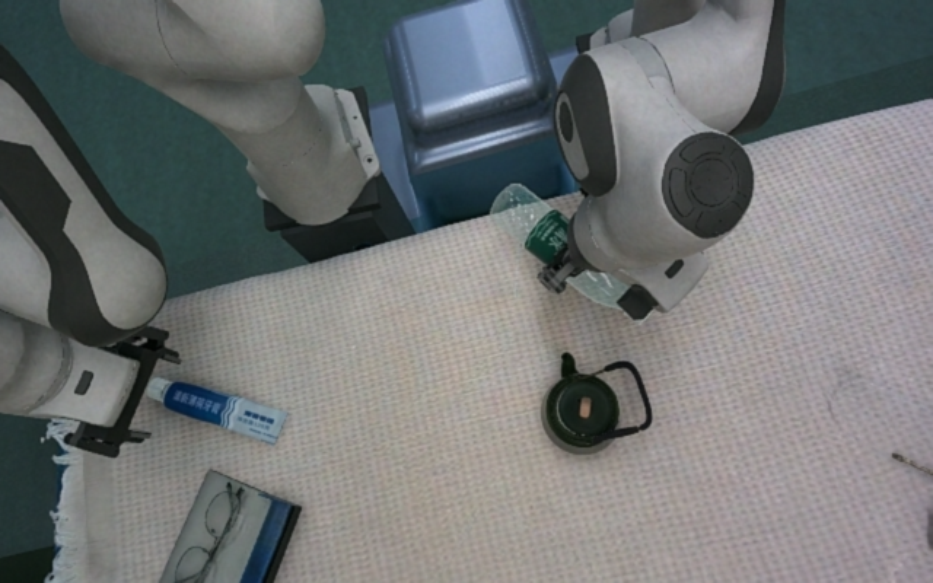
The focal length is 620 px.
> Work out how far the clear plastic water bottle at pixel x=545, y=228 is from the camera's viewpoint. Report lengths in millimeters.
728
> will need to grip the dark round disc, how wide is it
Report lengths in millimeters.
60
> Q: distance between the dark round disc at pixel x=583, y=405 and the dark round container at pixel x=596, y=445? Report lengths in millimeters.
49
